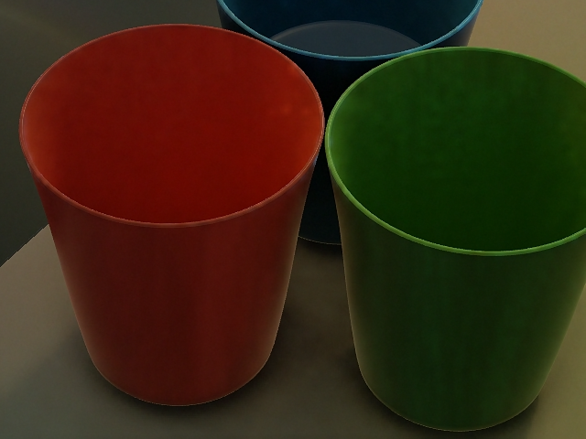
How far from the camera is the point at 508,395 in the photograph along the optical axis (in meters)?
0.478

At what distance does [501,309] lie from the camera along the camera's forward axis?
1.453 ft

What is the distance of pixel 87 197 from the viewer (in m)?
0.498

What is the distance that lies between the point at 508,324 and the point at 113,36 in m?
0.131

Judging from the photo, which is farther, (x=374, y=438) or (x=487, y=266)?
(x=374, y=438)

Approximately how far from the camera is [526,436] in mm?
493

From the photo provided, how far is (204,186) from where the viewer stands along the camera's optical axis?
51.2 cm

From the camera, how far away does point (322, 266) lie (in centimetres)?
53.7

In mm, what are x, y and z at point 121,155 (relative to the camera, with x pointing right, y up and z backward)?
(-48, 18, -500)

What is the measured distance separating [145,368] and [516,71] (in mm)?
128

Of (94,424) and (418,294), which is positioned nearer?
(418,294)

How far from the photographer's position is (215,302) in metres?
0.457

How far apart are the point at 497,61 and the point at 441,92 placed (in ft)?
0.057

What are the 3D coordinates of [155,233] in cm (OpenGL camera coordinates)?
(-3.3, -0.3, -43.0)

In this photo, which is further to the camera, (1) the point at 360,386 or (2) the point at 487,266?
(1) the point at 360,386

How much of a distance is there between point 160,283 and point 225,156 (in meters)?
0.067

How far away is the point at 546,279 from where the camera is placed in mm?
438
